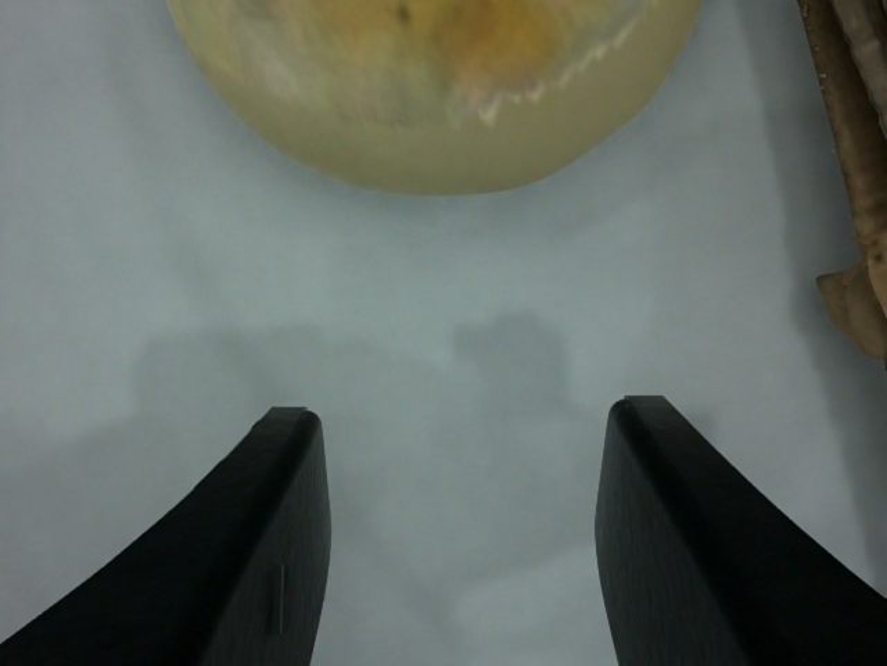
(1) how much do we translate the arm in the plane perpendicular to the gripper's axis to target the point at (453, 77)
Give it in inches.
Solution: left: 0.0 / up: 1.7
(2) How far to go forward till I'm level with the point at (566, 149) in inches?
Solution: 1.2
(3) how much the gripper must go left-right, up-down and front-back for touching the point at (290, 13) in inches?
Solution: left: 0.8 / up: 2.0 / forward: 1.0
(4) State the up/down offset of the point at (566, 149) from the gripper's pointing line in the gripper frame. Give it in inches.
Solution: up: 1.3
(5) In order to align with the point at (566, 149), should the arm translate left or right?
Solution: right
(6) What's the forward offset of the point at (453, 77) from the fingertips along the tool axis in inches?
Solution: 0.9
